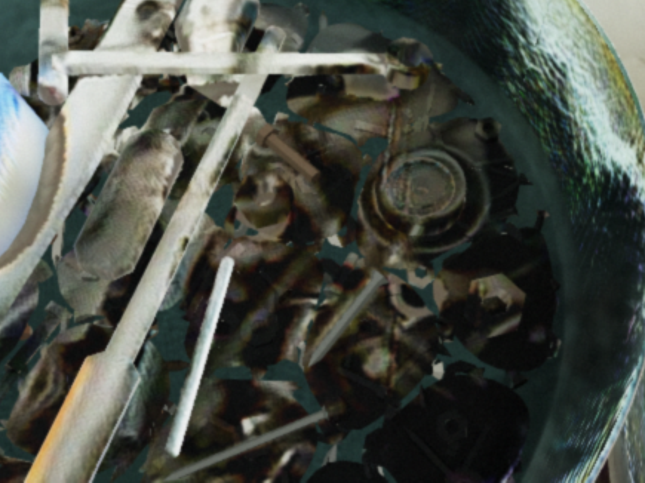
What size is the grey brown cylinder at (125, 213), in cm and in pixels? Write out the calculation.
Physical span ~ 5.7 cm
Edge pixels: (94, 275), (166, 133)
Span in pixels = sqrt((166 - 94)**2 + (275 - 133)**2) = 159 px
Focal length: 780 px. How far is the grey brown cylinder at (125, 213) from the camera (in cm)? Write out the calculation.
Distance from the camera = focal length * physical span / span in pixels = 780 * 5.7 / 159 = 28.0 cm
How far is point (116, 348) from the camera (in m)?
0.256
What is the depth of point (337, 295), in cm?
27.7
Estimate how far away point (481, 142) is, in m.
0.310
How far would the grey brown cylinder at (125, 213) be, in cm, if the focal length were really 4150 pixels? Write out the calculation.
Distance from the camera = focal length * physical span / span in pixels = 4150 * 5.7 / 159 = 148.8 cm
